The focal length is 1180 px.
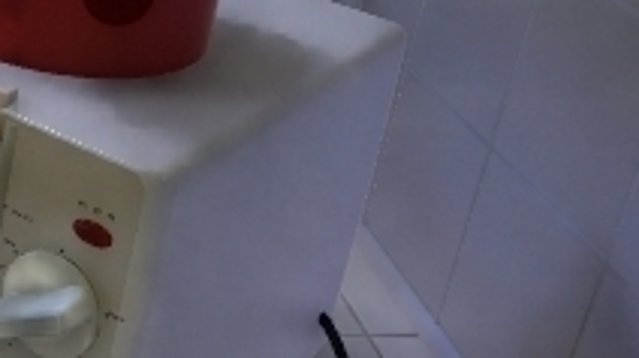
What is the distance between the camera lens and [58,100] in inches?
15.66

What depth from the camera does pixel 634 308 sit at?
21.37 inches

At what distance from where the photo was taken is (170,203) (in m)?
0.374

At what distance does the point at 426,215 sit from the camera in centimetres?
71.4

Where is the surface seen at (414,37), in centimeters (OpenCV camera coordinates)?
(5.8, -8.7, 73.3)

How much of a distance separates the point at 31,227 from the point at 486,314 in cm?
32.3

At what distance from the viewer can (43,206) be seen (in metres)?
0.388

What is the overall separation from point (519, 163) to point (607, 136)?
2.83 inches

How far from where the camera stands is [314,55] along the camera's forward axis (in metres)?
0.491

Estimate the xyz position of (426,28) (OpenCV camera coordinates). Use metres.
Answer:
(0.064, -0.091, 0.718)

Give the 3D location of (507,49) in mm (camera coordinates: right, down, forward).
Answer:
(98, -69, 637)

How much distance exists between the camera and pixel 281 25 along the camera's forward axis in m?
0.516

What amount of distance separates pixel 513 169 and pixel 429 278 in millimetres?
107

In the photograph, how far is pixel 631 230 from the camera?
1.787ft

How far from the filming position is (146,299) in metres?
0.386
